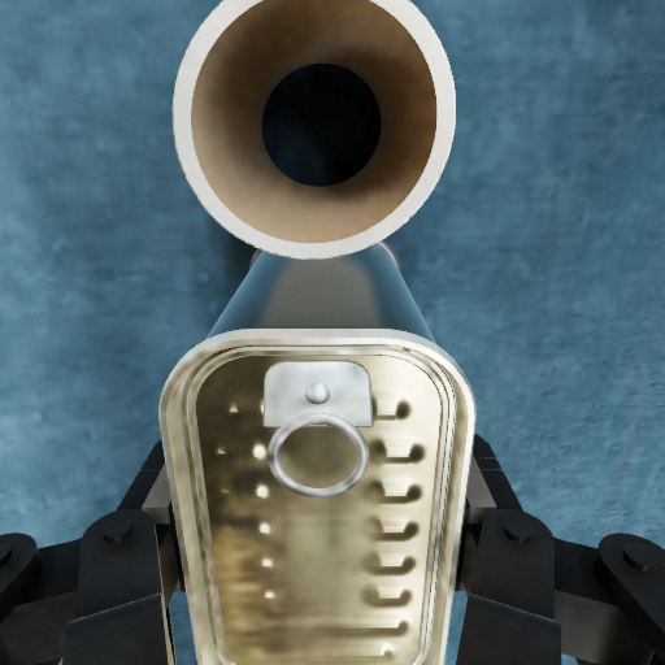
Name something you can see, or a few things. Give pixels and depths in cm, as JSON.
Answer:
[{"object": "cardboard tube", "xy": [409, 170], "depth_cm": 9.8}]

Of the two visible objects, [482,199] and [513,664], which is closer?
[513,664]

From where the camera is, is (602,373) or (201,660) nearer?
(201,660)

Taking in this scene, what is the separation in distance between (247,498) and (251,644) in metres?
0.042

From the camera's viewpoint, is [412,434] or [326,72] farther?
[326,72]

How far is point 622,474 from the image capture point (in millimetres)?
229

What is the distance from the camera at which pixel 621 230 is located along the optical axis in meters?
0.186

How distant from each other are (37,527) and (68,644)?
21.2 cm

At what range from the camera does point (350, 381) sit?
0.084 m

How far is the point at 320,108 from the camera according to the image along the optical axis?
0.555 ft

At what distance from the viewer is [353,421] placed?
8.7 centimetres

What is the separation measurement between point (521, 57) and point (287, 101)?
0.258 feet

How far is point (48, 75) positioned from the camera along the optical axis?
6.49 inches

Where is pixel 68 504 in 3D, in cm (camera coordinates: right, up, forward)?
(-12.4, -8.0, 23.2)

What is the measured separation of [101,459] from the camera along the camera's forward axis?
0.731 feet

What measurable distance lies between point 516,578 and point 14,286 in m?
0.198

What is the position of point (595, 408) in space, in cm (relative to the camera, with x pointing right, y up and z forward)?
(11.4, -3.3, 21.5)

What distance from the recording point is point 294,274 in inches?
4.68
